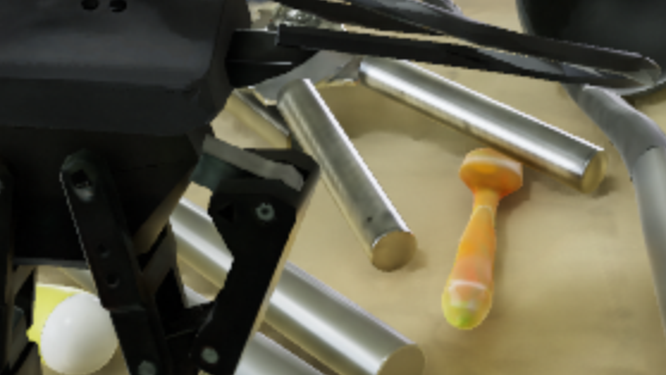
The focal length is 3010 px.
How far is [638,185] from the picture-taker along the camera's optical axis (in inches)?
40.78

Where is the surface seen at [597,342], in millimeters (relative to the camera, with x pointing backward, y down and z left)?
(-990, 51, -87)

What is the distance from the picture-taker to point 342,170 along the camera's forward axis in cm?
106.7

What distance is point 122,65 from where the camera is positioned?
26.08 inches

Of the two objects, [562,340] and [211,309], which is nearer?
[211,309]

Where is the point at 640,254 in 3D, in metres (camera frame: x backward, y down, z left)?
(-1.046, 0.023, -0.107)

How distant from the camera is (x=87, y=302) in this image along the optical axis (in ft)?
3.229

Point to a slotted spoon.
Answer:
(352, 349)

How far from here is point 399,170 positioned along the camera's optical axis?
1.122 m

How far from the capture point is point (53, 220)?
2.589ft

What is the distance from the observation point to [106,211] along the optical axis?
776 millimetres

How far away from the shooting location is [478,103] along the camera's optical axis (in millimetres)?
1106

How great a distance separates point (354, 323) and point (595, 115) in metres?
0.186

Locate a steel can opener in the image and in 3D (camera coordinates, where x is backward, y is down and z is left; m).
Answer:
(280, 118), at (-1.129, -0.026, 0.020)

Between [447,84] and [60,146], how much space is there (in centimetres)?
35.5

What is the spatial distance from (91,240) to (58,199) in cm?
1.5

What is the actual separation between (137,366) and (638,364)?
0.231 metres
